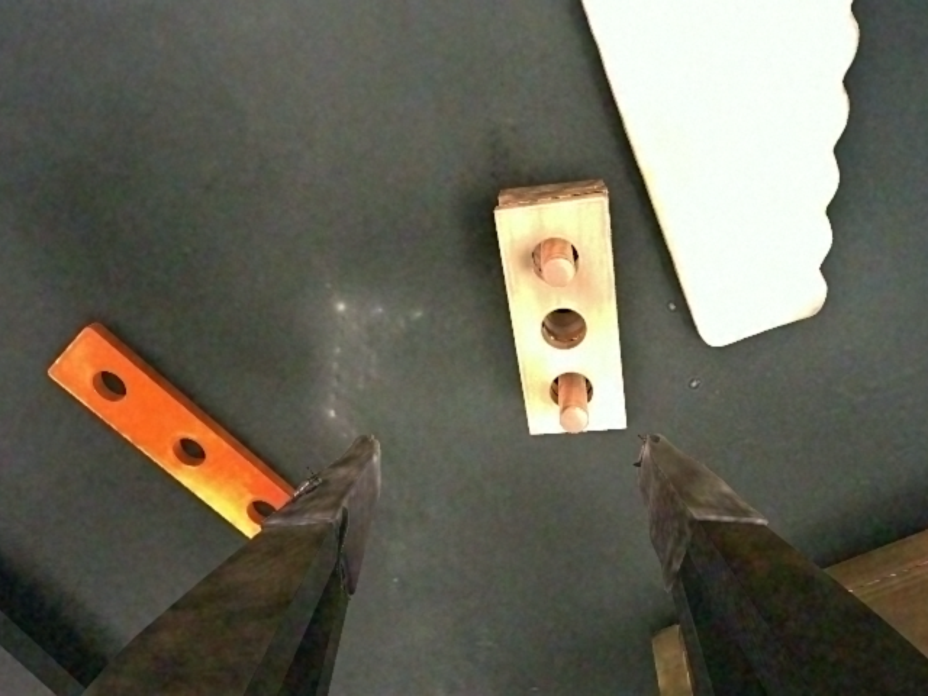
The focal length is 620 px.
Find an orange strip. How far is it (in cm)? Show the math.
Position in the image: (226, 489)
Edge pixels: (69, 345), (252, 501)
Span in the image = sqrt((252 - 69)^2 + (501 - 345)^2) = 240 px
Physical span ≈ 8.4 cm
Distance from the camera = focal length * physical span / span in the image = 620 * 8.4 / 240 = 21.7 cm
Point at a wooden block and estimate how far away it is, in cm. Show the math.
Position in the image: (586, 235)
Edge pixels: (512, 319), (615, 309)
Span in the image = sqrt((615 - 512)^2 + (319 - 309)^2) = 103 px
Physical span ≈ 2.8 cm
Distance from the camera = focal length * physical span / span in the image = 620 * 2.8 / 103 = 16.9 cm
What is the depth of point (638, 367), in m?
0.20
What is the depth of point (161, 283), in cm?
20.7
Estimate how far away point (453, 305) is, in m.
0.20
